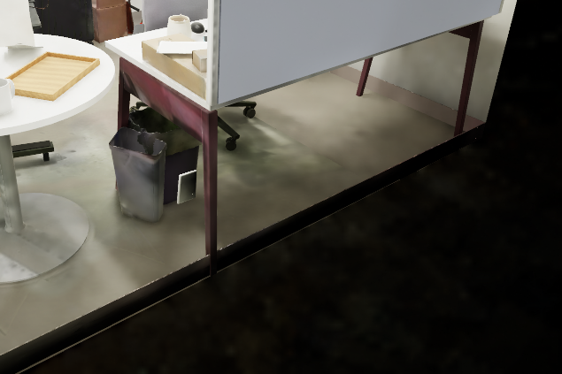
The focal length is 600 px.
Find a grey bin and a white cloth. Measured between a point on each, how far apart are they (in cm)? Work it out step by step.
Grey bin: at (132, 162), depth ≈ 251.4 cm
White cloth: at (18, 33), depth ≈ 233.0 cm
Difference across the image ≈ 65.9 cm
Depth difference = 251.4 - 233.0 = 18.4 cm
Total distance = sqrt(difference across the image^2 + depth difference^2) = sqrt(65.9^2 + 18.4^2) = 68.4 cm
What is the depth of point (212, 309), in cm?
220.9
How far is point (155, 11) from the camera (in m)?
3.20
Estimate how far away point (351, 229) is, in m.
2.66
